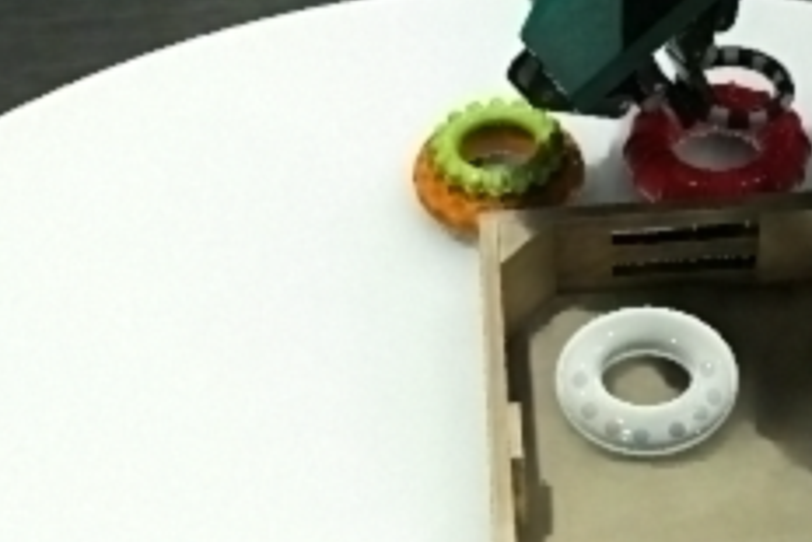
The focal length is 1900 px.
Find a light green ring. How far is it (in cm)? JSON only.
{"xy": [449, 141], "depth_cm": 96.5}
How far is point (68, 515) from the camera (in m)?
0.861
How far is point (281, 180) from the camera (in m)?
1.002
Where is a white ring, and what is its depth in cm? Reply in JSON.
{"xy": [596, 417], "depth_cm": 85.5}
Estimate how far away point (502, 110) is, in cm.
97.9
